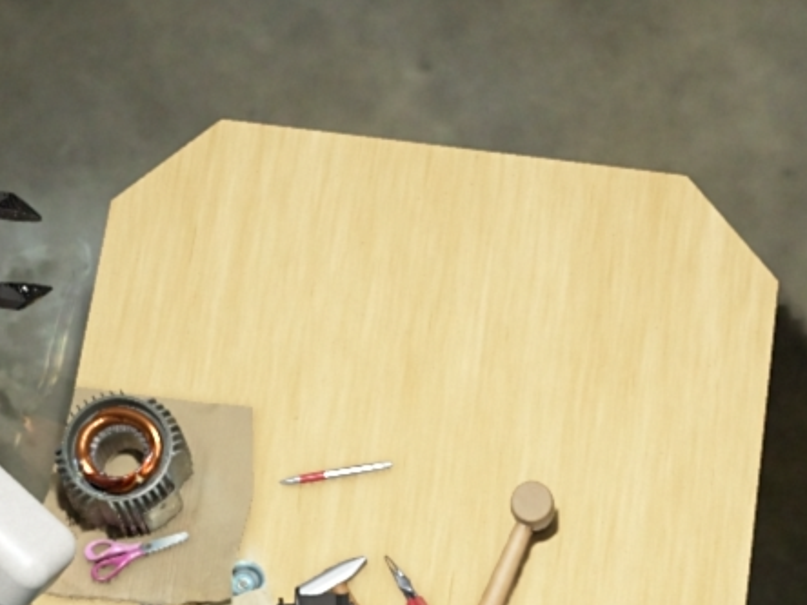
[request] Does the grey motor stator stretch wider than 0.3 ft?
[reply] Yes.
